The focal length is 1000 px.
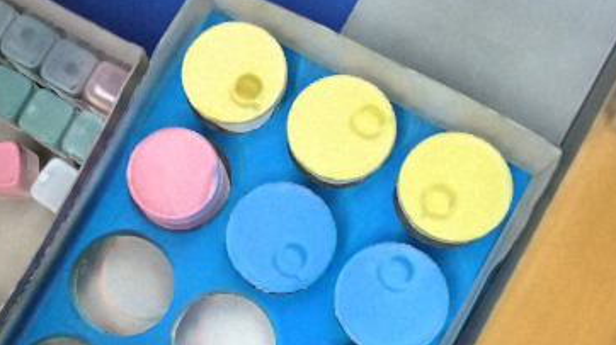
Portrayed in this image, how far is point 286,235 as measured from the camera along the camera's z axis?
0.440 metres

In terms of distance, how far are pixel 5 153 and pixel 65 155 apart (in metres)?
0.035

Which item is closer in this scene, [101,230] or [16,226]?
[101,230]

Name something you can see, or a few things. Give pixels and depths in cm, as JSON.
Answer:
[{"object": "yellow cylinder", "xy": [465, 179], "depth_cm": 44.5}, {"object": "pink block", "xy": [9, 158], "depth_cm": 46.3}]

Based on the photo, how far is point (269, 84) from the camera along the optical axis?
1.484 feet

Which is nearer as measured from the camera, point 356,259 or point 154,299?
point 356,259

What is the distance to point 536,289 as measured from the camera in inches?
14.44

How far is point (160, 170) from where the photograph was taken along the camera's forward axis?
0.438m

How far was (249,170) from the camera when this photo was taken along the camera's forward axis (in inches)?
18.38

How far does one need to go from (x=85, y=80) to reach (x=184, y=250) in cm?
9.4

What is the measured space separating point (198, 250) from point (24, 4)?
147mm

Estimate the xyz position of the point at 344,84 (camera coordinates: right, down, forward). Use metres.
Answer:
(0.016, -0.040, 0.452)

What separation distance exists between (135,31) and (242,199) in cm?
12.8

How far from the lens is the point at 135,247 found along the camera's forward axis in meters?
0.489

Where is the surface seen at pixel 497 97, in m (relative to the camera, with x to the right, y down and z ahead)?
(0.092, -0.037, 0.507)

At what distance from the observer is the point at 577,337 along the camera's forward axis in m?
0.364

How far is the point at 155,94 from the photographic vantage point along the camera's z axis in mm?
468
